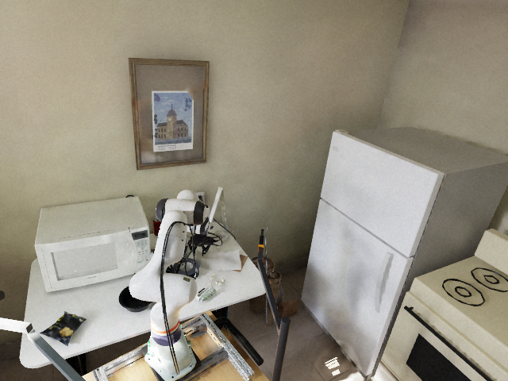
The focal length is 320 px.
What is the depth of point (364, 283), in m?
2.00
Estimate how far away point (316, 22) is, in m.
2.15
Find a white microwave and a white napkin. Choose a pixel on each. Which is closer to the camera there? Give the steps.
White microwave: pixel (116, 232), depth ~ 167.1 cm
White napkin: pixel (224, 259), depth ~ 200.0 cm
Compare the depths: 167.1 < 200.0
Closer: white microwave
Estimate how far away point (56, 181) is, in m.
1.80
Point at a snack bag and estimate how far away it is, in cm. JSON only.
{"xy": [58, 328], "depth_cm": 140.7}
